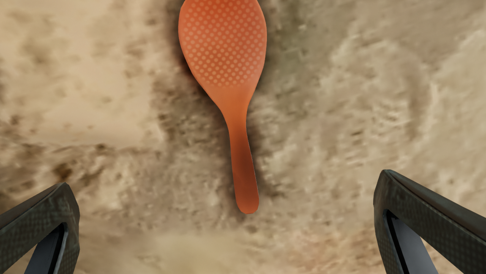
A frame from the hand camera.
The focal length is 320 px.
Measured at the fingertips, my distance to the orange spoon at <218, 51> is 0.220 m.
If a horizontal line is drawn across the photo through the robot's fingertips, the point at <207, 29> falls above it.
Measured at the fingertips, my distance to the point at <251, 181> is 0.209 m.
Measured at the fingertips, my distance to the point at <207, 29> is 0.223 m.
